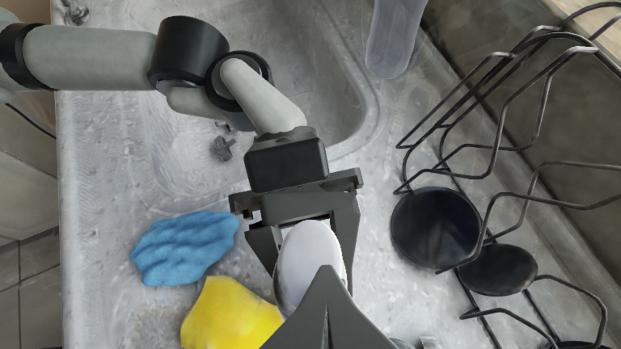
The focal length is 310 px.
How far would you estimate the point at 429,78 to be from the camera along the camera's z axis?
44.9 centimetres

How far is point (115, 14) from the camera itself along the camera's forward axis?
551 mm

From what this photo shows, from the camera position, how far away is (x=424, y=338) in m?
0.304

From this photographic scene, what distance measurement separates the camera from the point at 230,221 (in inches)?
14.17

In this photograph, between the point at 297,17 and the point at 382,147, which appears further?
the point at 297,17

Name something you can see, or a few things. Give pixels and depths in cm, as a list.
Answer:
- blue cloth (183,239): 34.6 cm
- black wire rack (597,53): 22.2 cm
- small black burner cap (504,265): 30.5 cm
- translucent plastic bottle (404,17): 35.8 cm

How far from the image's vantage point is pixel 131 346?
1.073 feet

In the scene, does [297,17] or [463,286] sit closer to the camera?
[463,286]

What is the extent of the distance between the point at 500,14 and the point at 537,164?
0.563 ft

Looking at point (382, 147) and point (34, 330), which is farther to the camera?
point (34, 330)

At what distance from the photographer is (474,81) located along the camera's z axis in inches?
15.97

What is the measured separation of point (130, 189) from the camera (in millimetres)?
405

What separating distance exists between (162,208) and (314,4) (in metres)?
0.412

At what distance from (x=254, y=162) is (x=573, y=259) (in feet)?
1.189

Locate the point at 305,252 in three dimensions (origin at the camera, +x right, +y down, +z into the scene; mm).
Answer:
(-2, 34, 134)

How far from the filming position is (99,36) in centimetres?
27.7

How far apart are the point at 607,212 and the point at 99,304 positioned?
20.93 inches

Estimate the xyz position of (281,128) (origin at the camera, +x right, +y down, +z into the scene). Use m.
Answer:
(-0.022, -0.036, 0.243)
